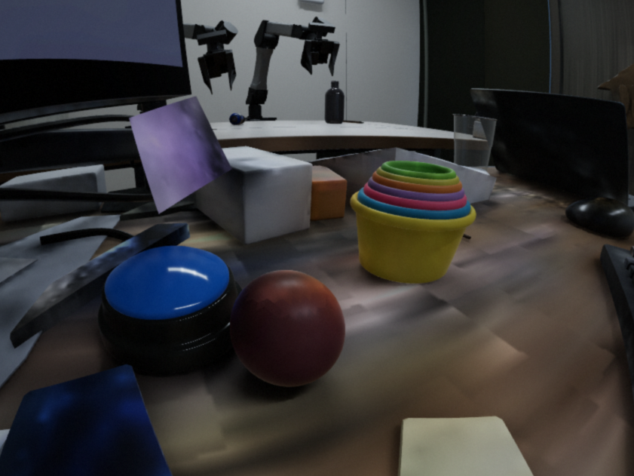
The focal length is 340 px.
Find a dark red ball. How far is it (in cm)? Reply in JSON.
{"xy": [274, 325], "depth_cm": 11.0}
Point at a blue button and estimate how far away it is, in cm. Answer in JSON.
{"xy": [189, 294], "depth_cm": 13.9}
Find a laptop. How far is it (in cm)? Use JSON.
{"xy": [532, 132], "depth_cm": 51.6}
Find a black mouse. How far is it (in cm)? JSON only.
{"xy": [614, 224], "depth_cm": 28.0}
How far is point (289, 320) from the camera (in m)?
0.110
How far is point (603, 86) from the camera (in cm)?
114.8
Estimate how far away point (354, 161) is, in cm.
35.4
